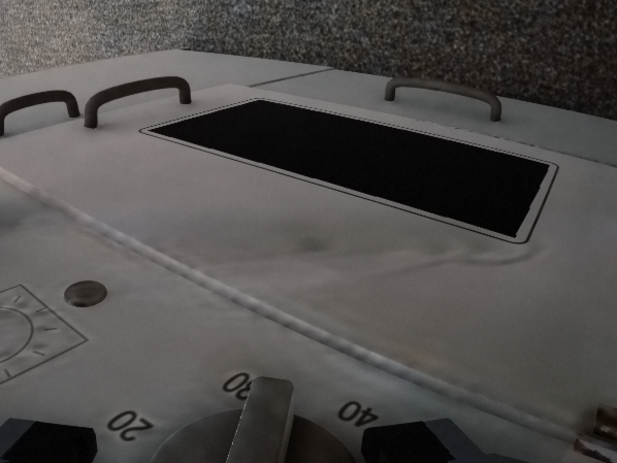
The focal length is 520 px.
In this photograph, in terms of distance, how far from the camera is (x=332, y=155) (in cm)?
25.6

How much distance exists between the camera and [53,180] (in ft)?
0.67

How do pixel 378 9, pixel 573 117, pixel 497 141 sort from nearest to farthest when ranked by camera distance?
pixel 497 141, pixel 573 117, pixel 378 9

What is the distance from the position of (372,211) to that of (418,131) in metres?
0.12

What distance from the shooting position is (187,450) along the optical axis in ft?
0.27

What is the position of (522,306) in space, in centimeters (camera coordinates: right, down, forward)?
(6.4, 2.3, 14.5)

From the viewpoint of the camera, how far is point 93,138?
0.26 m

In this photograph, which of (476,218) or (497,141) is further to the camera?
(497,141)

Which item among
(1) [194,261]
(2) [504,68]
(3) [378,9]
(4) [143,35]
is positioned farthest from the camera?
(4) [143,35]

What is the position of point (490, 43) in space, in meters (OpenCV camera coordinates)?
(0.184, -0.178, 0.467)

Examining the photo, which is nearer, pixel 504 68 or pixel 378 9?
pixel 504 68

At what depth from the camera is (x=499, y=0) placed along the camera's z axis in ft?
1.46

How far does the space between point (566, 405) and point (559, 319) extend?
37mm

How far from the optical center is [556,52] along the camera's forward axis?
0.43 metres

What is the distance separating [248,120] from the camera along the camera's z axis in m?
0.31

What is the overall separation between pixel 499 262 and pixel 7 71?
1.23 metres

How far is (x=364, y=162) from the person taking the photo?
0.817 ft

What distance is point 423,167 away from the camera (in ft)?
0.81

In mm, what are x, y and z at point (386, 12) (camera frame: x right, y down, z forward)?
(88, -229, 514)

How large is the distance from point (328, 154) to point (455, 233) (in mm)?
92

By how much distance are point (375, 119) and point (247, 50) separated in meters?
0.37

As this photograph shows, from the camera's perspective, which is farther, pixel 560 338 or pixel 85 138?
pixel 85 138

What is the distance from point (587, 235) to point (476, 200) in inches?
1.99
